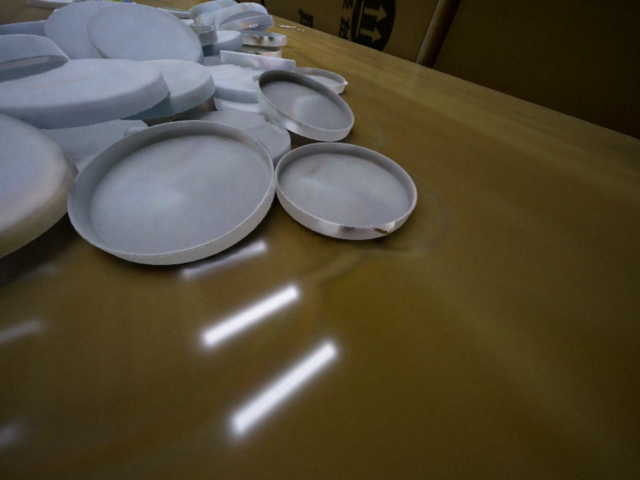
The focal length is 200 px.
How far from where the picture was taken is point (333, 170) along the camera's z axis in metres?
0.086

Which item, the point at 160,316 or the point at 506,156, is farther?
the point at 506,156

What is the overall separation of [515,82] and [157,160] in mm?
415

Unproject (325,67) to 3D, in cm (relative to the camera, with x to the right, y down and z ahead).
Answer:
(0.6, -19.6, 22.2)

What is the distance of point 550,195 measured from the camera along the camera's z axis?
0.097 meters

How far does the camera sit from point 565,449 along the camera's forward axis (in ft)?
0.123

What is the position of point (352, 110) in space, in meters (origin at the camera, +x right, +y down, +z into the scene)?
(0.024, -0.094, 0.142)

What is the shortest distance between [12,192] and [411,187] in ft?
0.369

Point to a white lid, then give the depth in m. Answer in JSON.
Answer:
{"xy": [362, 195], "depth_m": 0.077}

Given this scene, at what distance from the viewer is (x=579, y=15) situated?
208 millimetres

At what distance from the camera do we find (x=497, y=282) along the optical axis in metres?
0.060

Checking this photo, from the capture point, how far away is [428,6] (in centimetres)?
29.3

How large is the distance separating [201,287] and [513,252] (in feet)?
0.330

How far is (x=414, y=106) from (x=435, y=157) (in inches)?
3.47

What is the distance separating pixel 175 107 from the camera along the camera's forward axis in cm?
8.4

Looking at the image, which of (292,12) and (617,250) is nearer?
(617,250)

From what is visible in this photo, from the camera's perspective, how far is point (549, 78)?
9.35 inches

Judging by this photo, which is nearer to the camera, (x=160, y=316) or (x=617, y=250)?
(x=160, y=316)
